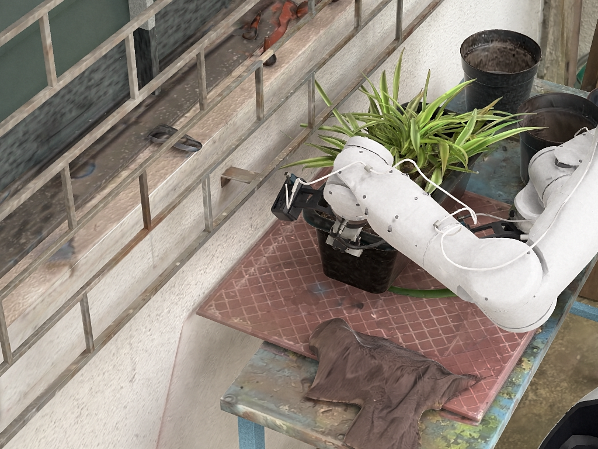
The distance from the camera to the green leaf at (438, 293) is 8.4 feet.
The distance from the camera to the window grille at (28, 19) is 5.8 feet.
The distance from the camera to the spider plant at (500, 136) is 8.5 feet.
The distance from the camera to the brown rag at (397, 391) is 7.8 feet.
